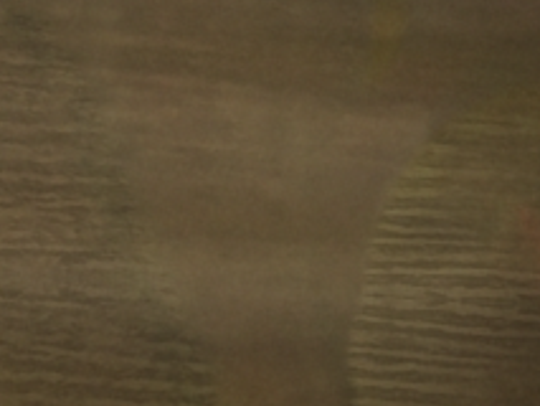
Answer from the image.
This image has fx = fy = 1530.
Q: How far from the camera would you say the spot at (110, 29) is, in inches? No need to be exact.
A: 12 inches.
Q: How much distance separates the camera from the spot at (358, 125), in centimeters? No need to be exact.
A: Its depth is about 31 centimeters.
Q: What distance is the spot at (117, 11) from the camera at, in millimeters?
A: Depth: 307 millimeters.
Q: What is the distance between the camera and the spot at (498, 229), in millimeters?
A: 314 millimeters.
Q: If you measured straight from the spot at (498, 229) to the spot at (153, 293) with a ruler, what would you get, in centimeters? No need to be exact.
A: The distance is about 7 centimeters.
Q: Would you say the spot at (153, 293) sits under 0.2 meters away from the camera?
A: nope
